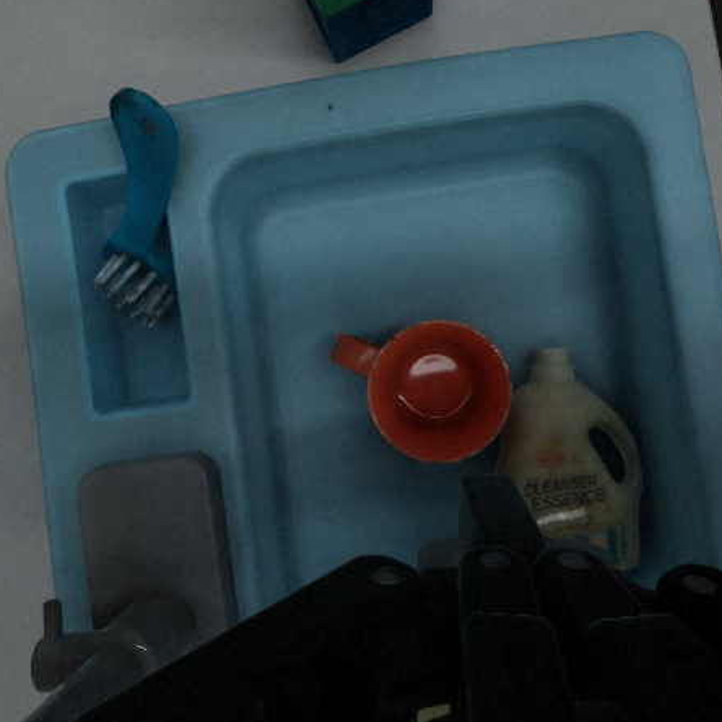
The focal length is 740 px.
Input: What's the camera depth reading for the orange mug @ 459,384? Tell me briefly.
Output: The depth of the orange mug @ 459,384 is 13.2in.
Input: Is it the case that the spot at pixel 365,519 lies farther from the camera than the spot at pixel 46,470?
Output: yep
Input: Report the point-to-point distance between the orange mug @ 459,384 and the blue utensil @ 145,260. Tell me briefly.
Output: The straight-line distance between the orange mug @ 459,384 and the blue utensil @ 145,260 is 5.7in.
